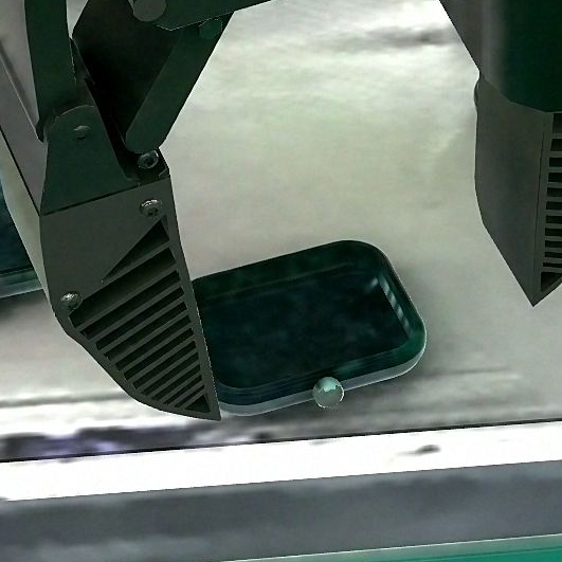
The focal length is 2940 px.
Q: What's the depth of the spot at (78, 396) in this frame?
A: ~58.7 cm.
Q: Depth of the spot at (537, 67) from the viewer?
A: ~32.8 cm.
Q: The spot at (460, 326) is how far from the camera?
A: ~59.5 cm.
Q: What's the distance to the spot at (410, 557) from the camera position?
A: ~49.7 cm.
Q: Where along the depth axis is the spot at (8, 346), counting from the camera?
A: ~59.9 cm.
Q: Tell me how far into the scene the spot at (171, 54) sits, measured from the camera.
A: ~45.1 cm.
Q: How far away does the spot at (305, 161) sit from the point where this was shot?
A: ~63.8 cm.
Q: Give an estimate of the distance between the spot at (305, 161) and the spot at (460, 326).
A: ~6.4 cm.
